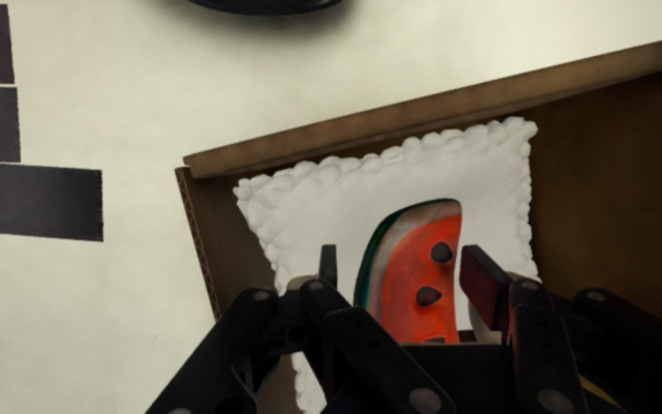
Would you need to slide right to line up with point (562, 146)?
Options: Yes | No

Yes

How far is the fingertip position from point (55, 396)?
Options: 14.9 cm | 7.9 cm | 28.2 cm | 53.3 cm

28.2 cm

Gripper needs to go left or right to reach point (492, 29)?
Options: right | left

right

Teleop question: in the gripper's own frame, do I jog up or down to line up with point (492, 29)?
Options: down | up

up

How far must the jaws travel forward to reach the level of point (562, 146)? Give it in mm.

11 mm

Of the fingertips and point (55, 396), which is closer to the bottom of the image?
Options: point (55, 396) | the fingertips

point (55, 396)

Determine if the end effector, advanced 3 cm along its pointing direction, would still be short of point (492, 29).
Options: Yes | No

Yes

